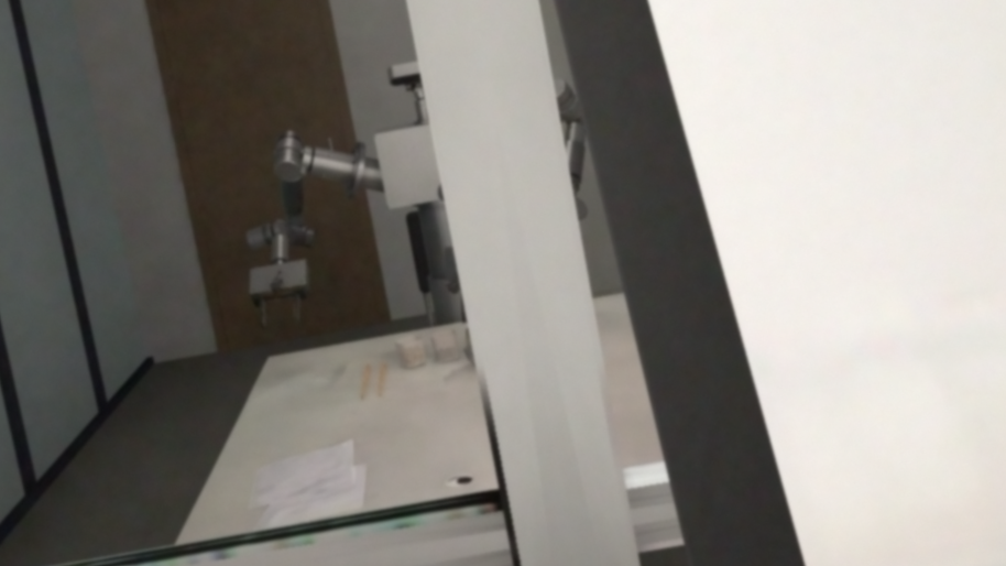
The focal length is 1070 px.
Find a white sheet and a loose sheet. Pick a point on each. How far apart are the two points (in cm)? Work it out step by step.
White sheet: at (317, 503), depth ≈ 191.5 cm
Loose sheet: at (265, 479), depth ≈ 207.5 cm
Gap in the image plane ≈ 11.4 cm
Depth gap = 207.5 − 191.5 = 16.0 cm
Distance = √(gap in the image plane² + depth gap²) = √(11.4² + 16.0²) = 19.6 cm
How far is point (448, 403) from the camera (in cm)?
230.9
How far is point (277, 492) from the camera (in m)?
1.998
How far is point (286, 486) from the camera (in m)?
2.021
